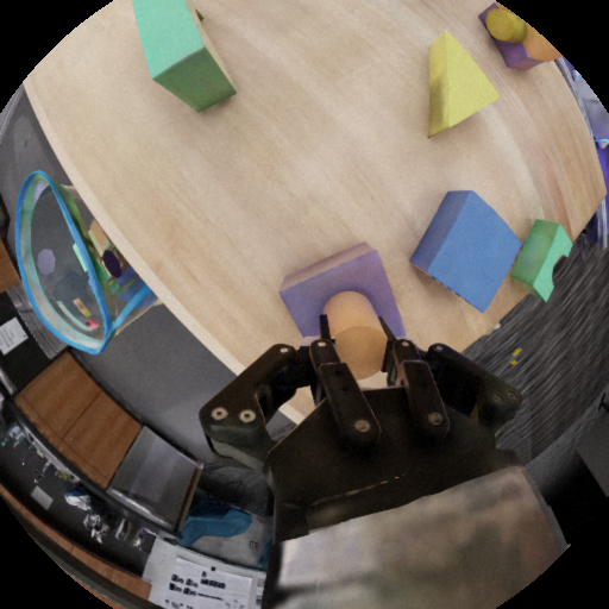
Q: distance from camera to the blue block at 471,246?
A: Roughly 15.5 cm.
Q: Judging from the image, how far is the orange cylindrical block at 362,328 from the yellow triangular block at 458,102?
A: About 18.1 cm apart.
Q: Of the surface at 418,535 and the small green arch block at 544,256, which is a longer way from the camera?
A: Probably the small green arch block at 544,256.
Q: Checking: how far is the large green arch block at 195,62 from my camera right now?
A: Close to 8.7 cm.
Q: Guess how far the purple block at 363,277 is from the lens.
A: Roughly 16.8 cm from the viewpoint.
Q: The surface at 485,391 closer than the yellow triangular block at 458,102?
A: yes
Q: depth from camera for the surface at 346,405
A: Depth: 7.6 cm.
